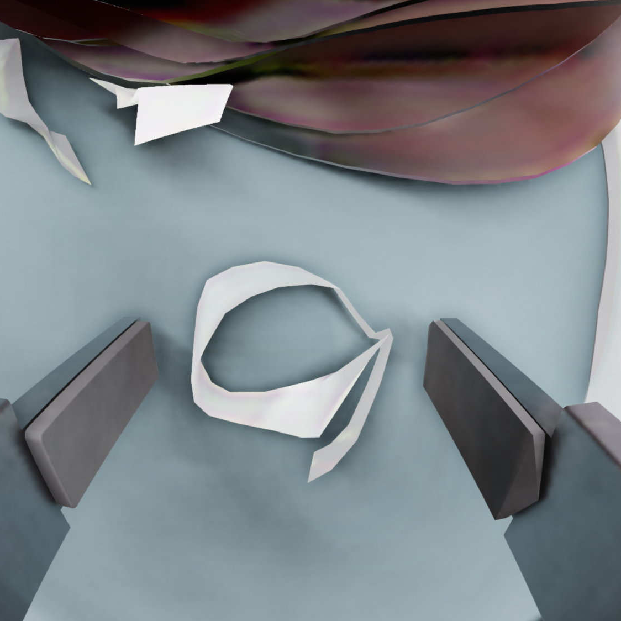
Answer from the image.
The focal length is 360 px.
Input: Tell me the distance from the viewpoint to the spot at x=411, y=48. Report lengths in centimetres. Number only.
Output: 6.9
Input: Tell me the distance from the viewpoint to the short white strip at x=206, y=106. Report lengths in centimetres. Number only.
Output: 5.9
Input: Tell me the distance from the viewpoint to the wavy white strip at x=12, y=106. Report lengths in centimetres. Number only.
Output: 6.9
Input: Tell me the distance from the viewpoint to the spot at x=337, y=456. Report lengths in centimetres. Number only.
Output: 7.3
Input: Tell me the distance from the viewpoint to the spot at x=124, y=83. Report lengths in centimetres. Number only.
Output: 7.6
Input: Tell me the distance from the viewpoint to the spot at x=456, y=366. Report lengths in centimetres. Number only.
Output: 6.1
